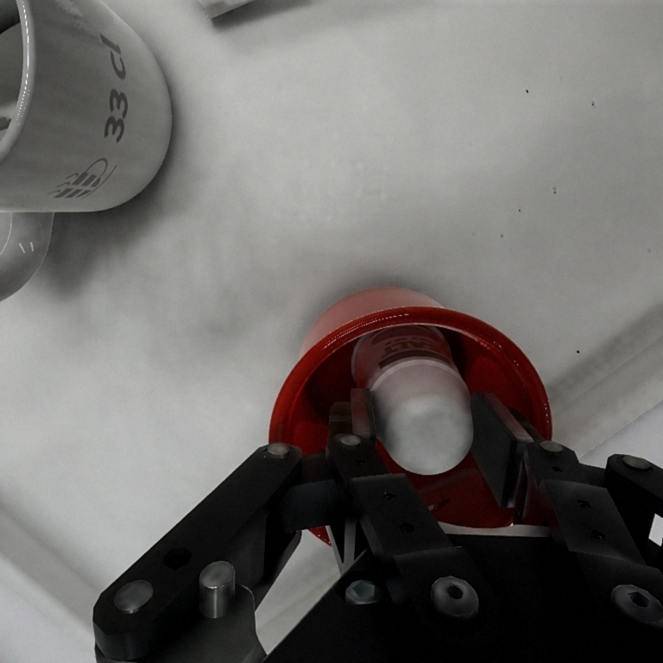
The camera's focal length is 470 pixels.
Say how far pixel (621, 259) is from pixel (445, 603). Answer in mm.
It comes to 206 mm.
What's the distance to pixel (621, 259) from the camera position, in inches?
Around 8.5 in.
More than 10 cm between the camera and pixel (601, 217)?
Yep
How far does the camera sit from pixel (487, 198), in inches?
8.2 in, roughly.
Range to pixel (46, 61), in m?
0.111 m or so.
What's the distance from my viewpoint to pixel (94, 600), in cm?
24.9 cm or so.
